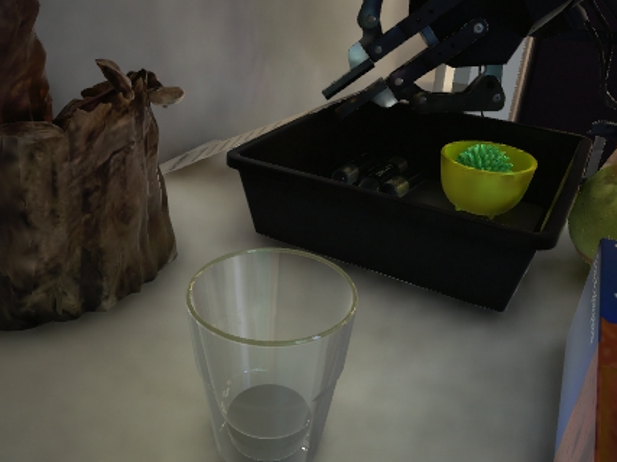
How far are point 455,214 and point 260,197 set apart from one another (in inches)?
4.30

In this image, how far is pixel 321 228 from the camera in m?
0.299

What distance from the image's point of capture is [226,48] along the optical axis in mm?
458

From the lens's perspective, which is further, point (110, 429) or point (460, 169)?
point (460, 169)

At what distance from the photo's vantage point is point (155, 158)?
26.1cm

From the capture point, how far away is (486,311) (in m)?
0.274

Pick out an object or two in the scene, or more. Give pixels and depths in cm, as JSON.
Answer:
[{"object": "small clear glass", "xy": [242, 344], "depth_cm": 14.7}, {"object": "thick battery", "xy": [348, 169], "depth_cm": 38.7}]

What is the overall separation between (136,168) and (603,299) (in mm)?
186

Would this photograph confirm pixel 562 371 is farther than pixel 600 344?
Yes

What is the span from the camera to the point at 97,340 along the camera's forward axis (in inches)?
9.45

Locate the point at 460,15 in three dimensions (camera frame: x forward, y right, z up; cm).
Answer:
(35.1, 9.4, 13.4)

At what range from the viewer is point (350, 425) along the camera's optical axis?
20.6 centimetres

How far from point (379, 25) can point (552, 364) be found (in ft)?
0.754

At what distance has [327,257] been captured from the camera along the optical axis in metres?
0.311

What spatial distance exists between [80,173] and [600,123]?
1.094 m

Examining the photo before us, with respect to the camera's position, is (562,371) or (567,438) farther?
(562,371)

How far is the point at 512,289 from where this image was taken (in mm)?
259

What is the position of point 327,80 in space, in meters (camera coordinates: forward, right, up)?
(0.669, 0.022, 0.179)
